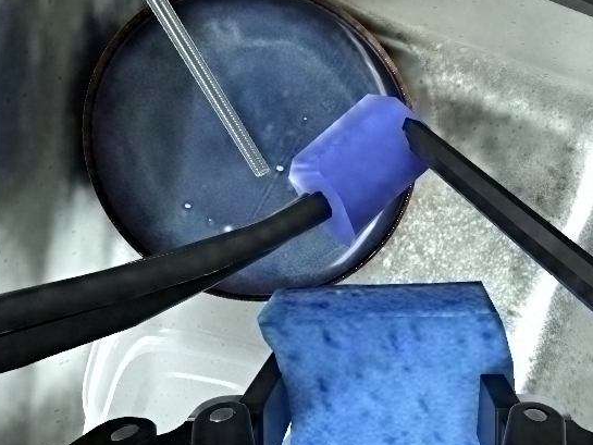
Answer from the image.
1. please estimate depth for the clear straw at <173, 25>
24.5 cm
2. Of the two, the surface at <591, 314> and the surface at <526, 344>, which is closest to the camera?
The surface at <591, 314>
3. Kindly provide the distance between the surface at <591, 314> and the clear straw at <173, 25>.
35.2 cm
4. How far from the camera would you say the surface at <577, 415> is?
26.0 cm
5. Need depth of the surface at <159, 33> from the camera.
26.2 cm
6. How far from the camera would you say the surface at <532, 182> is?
28.3 cm
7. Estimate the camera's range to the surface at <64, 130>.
28.1 cm
